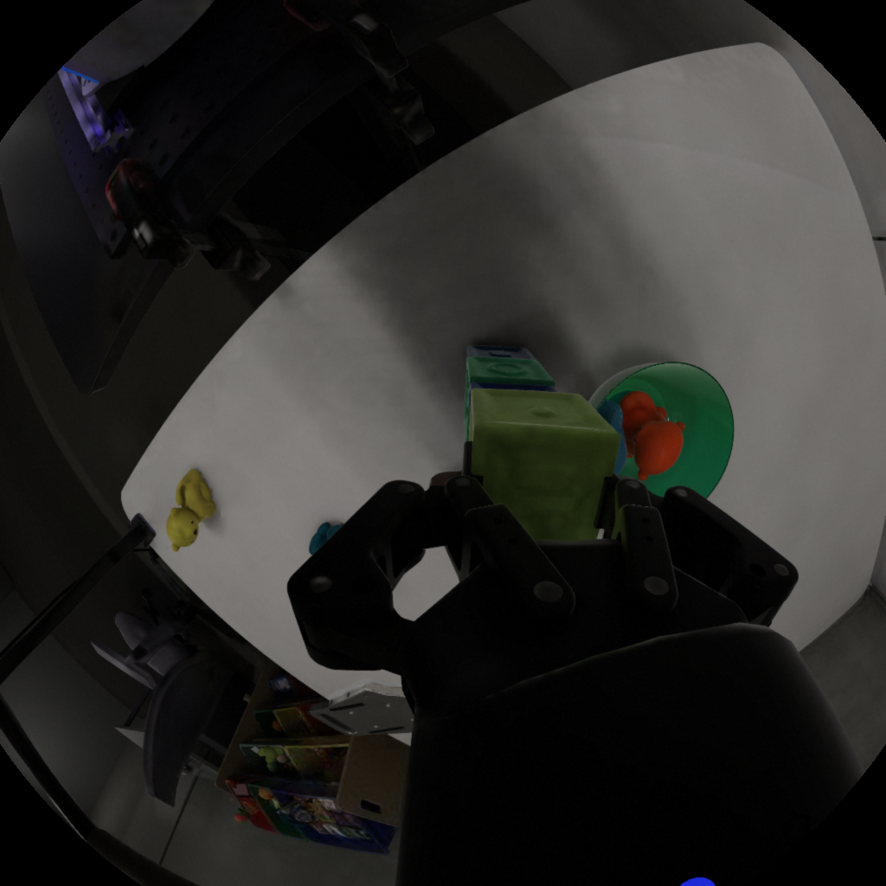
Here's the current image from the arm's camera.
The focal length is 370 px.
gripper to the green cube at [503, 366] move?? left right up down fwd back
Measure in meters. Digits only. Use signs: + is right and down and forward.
-0.002, -0.024, 0.103
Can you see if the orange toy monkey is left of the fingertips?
No.
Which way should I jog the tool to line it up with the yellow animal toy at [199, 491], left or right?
left
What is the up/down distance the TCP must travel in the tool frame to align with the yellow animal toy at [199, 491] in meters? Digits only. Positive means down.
0.131
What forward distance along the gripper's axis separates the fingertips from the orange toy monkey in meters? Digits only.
0.114
